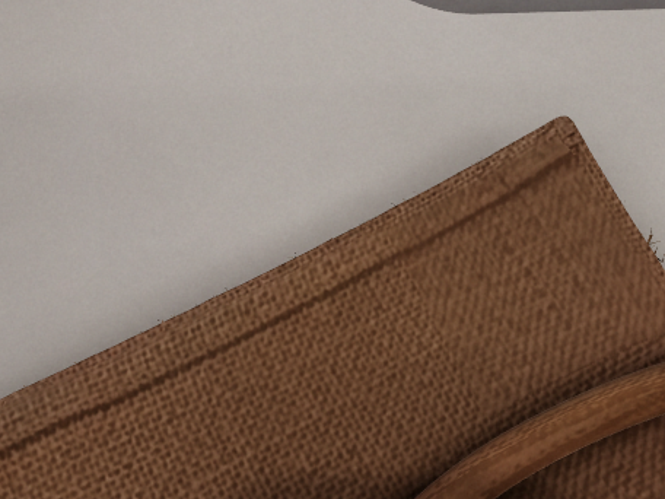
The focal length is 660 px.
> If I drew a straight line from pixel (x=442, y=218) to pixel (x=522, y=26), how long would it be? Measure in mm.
approx. 134 millimetres
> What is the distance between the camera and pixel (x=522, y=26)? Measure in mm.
approx. 289 millimetres
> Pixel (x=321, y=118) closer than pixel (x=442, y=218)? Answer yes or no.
no
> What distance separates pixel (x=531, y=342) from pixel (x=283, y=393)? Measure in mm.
approx. 76 millimetres
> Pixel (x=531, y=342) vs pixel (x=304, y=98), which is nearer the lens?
pixel (x=531, y=342)
